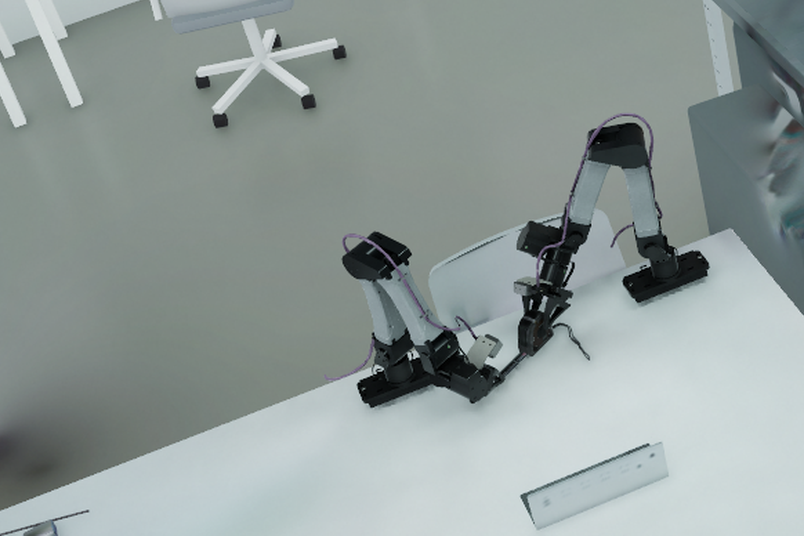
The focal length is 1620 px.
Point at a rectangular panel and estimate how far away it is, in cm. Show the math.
Position in the image: (615, 484)
Opposite edges: (531, 513), (665, 458)
Apparent span = √((665 - 531)² + (513 - 458)²) = 145 px
Physical span ≈ 29.4 cm
Distance = focal length · physical span / apparent span = 1620 · 29.4 / 145 = 328.5 cm
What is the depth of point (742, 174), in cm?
449.3
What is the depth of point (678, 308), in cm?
374.7
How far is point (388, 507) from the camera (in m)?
3.43
